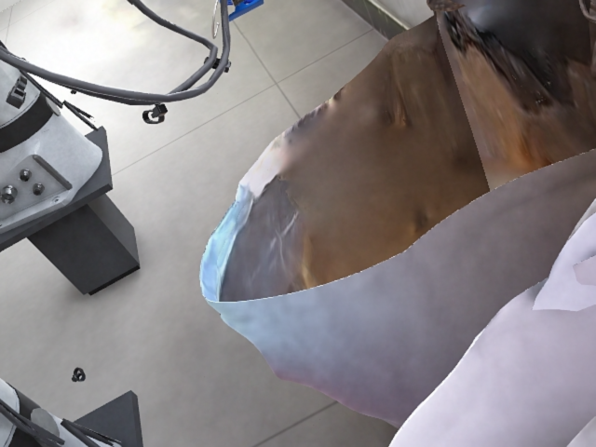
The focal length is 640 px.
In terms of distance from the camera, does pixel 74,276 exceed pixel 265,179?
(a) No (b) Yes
(b) Yes
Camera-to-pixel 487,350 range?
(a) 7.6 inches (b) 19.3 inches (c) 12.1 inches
(c) 12.1 inches
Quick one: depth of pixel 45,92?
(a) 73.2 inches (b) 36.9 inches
(b) 36.9 inches
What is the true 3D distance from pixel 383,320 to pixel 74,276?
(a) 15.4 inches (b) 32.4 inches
(b) 32.4 inches
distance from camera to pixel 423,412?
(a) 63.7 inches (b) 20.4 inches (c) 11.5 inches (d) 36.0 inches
(c) 11.5 inches
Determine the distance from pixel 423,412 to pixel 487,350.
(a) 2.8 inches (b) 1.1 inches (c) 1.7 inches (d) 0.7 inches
(c) 1.7 inches
